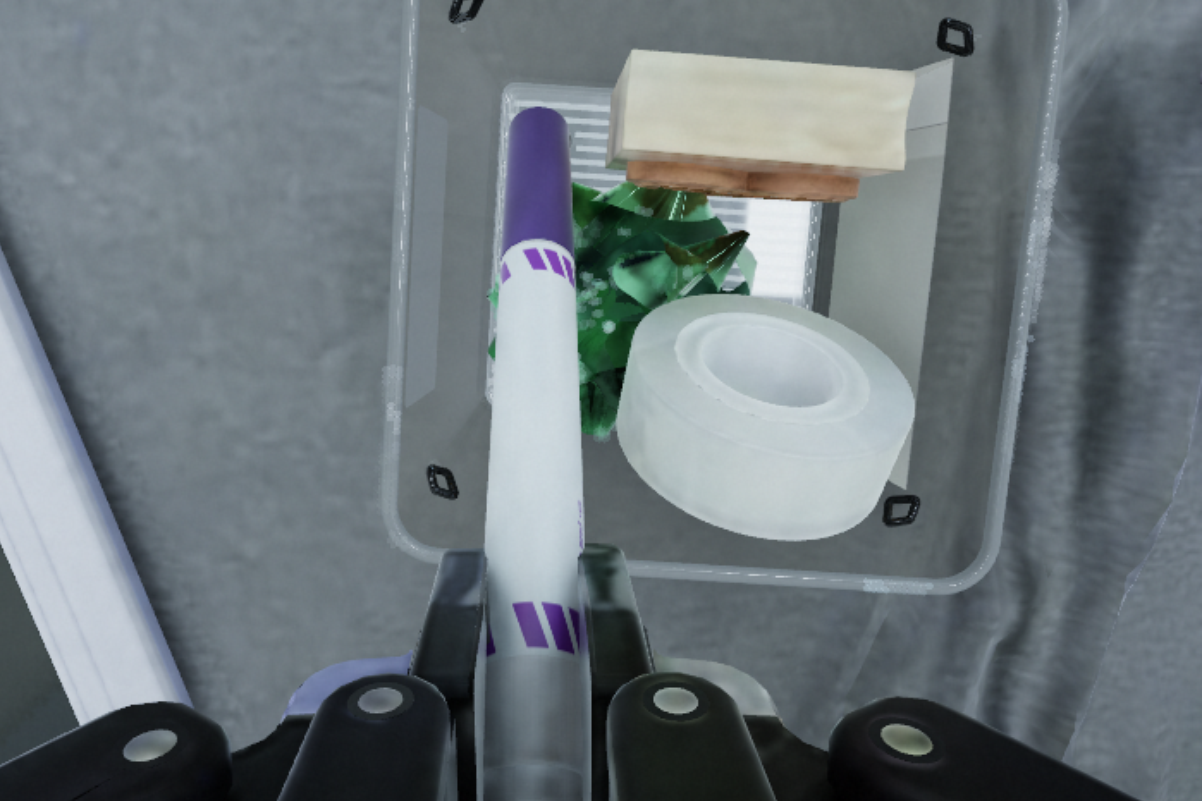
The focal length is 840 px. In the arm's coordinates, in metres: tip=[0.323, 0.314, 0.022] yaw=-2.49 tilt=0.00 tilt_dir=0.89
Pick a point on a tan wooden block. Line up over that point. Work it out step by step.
Tan wooden block: pixel (673, 124)
Spot straight below the gripper: (535, 570)
Offset right in the picture ~ 0.025 m
Offset up in the picture ~ 0.074 m
Picture right, in the arm's axes = (cos(yaw), sin(yaw)) = (cos(-2.49), sin(-2.49)) = (-0.795, -0.606)
Picture up, in the arm's axes = (-sin(yaw), cos(yaw)) = (0.606, -0.795)
Move = offset right * picture right + offset up * picture up = 0.025 * (-0.795, -0.606) + 0.074 * (0.606, -0.795) = (0.025, -0.074) m
New position = tip + move = (0.323, 0.314) + (0.025, -0.074) = (0.348, 0.240) m
Distance to move = sqrt(0.025**2 + (-0.074)**2) = 0.078 m
Lined up to begin with (within 0.02 m)? 0.078 >= 0.02, so no
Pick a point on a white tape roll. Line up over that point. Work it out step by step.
White tape roll: pixel (742, 461)
Spot straight below the gripper: (535, 570)
Offset right in the picture ~ 0.034 m
Offset up in the picture ~ 0.017 m
Picture right, in the arm's axes = (cos(yaw), sin(yaw)) = (cos(-2.49), sin(-2.49)) = (-0.795, -0.606)
Picture up, in the arm's axes = (-sin(yaw), cos(yaw)) = (0.606, -0.795)
Move = offset right * picture right + offset up * picture up = 0.034 * (-0.795, -0.606) + 0.017 * (0.606, -0.795) = (-0.017, -0.034) m
New position = tip + move = (0.323, 0.314) + (-0.017, -0.034) = (0.306, 0.280) m
Distance to move = sqrt((-0.017)**2 + (-0.034)**2) = 0.038 m
Lined up to begin with (within 0.02 m)? 0.038 >= 0.02, so no
